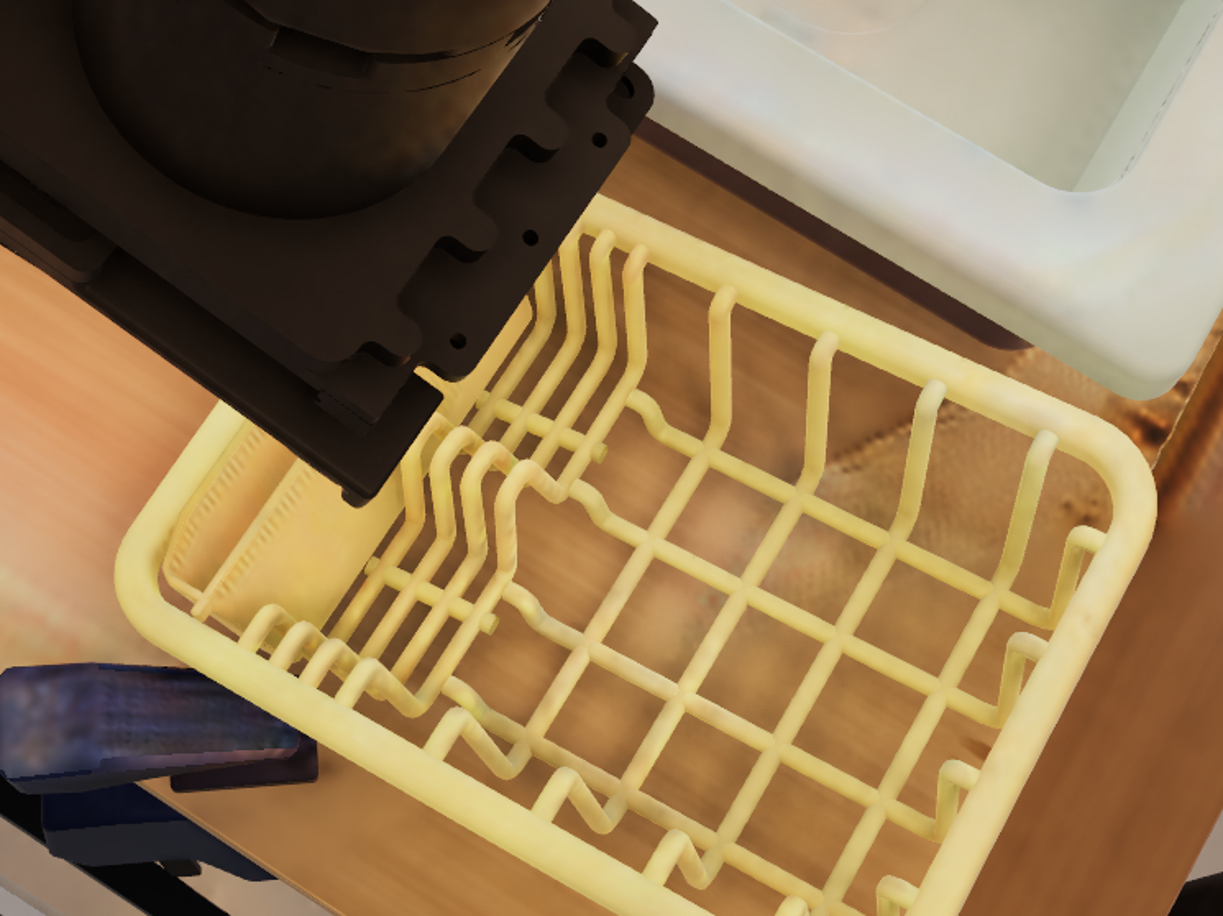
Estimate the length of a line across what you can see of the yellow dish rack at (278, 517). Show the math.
Physical span ~ 13.1 cm
Edge pixels: (483, 837), (774, 274)
Span in pixels = sqrt((774 - 483)**2 + (837 - 274)**2) = 634 px
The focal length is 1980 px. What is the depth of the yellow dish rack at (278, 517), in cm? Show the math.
Distance = focal length * physical span / span in pixels = 1980 * 13.1 / 634 = 40.9 cm
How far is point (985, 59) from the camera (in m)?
0.469
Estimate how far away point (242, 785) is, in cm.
42.3
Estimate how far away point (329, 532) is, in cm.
42.5
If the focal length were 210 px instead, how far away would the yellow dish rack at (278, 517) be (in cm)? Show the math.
Distance = focal length * physical span / span in pixels = 210 * 13.1 / 634 = 4.3 cm
